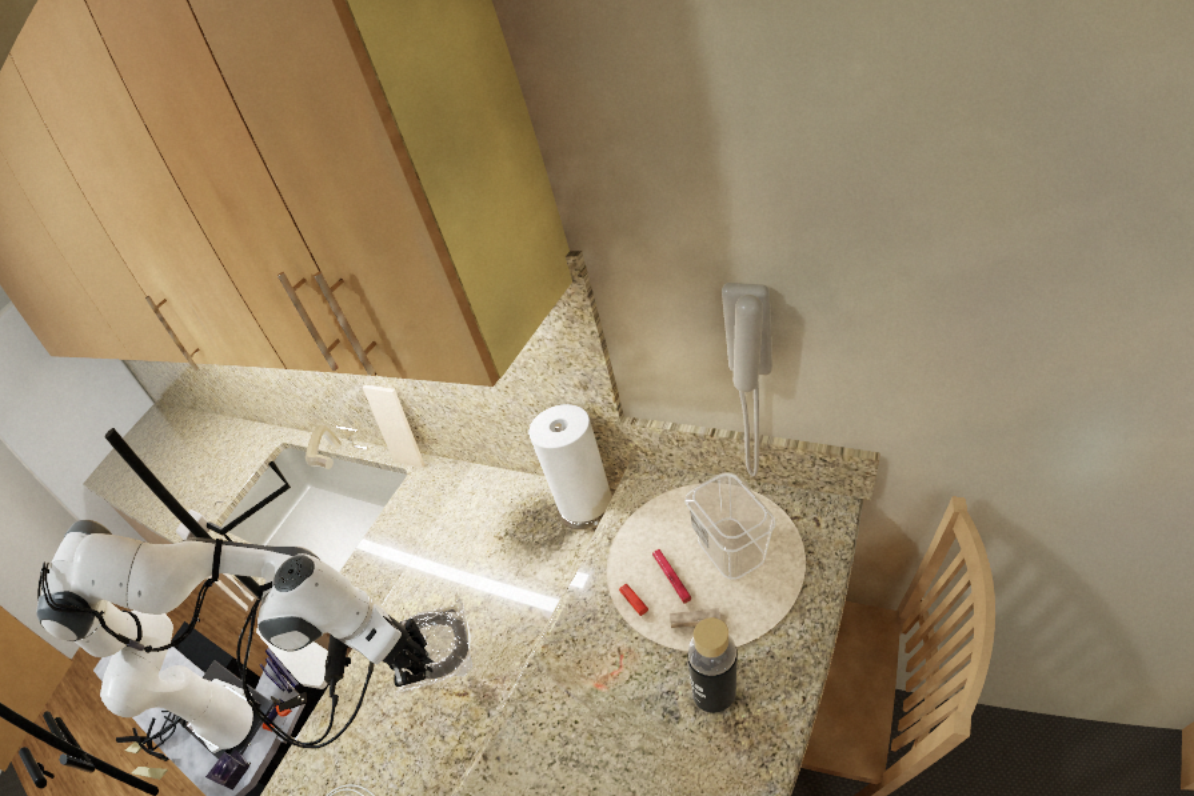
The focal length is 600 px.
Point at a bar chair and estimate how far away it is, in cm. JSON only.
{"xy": [862, 698], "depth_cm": 108.8}
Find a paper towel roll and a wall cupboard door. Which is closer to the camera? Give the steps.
Paper towel roll: pixel (574, 480), depth: about 126.1 cm
Wall cupboard door: pixel (247, 200), depth: about 78.0 cm
Comparison: 78.0 < 126.1
Closer to the camera: wall cupboard door
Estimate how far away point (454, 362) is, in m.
0.860
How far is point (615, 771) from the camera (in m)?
0.863
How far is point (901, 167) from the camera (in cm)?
62.1
